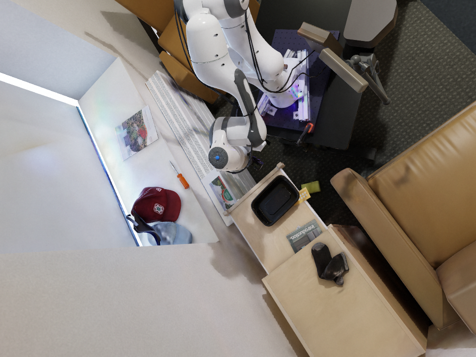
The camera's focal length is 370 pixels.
Prompt: More than 0.4 meters wide: is that true of the dark red cap at (167, 207)? Write 1 for yes and 0 for no.
Response: 0

Prompt: How big is the black container along its longest side in m?
Response: Around 0.23 meters

Prompt: What's the actual width of the black container in m?
Response: Around 0.15 meters

Prompt: Which is closest to the camera between the black container and the printed paper at (129, 142)?
Response: The black container

Prompt: Say how far the black cap at (142, 226) is from the printed paper at (129, 142). (Unit: m)
Response: Around 0.52 meters

